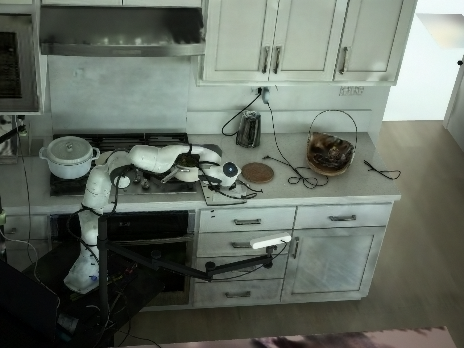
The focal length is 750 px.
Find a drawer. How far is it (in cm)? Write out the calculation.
Pixel: (269, 291)
Edge pixels: (192, 294), (281, 290)
Apparent span = √((281 - 192)² + (294 - 290)²) = 89 px
True span ≈ 53.1 cm
Depth = focal length × true span / apparent span = 750 × 53.1 / 89 = 447.5 cm
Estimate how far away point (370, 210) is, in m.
4.180
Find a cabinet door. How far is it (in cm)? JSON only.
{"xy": [372, 32], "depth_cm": 386.8}
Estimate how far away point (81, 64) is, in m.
4.038
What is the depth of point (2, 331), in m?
3.212
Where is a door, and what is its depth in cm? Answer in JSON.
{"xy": [335, 252], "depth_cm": 435.1}
